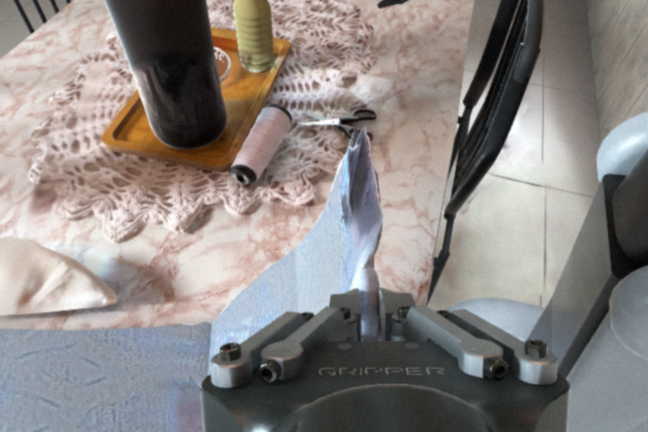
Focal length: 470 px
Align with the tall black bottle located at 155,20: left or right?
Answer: left
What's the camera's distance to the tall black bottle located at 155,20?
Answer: approx. 52.8 centimetres
